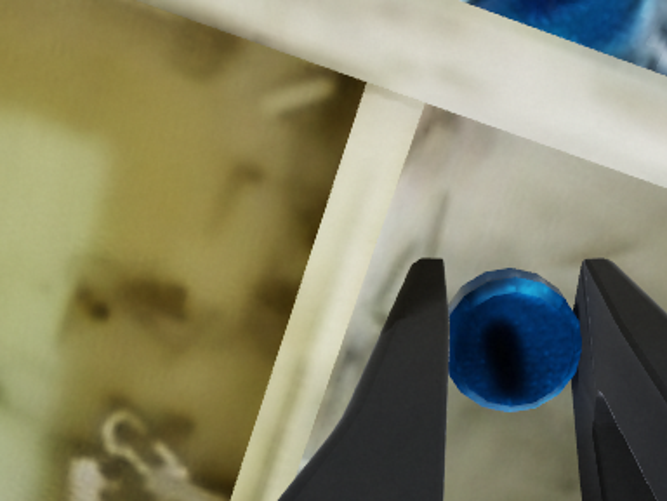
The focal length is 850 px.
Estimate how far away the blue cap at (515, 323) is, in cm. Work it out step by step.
Actual size ≈ 1.6 cm
Opposite edges: (515, 268), (515, 412)
Apparent size = 412 - 268 = 144 px
Depth = focal length * actual size / apparent size = 850 * 1.6 / 144 = 9.4 cm
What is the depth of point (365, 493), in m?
0.053
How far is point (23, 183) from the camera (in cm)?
9.9
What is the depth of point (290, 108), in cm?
9.7
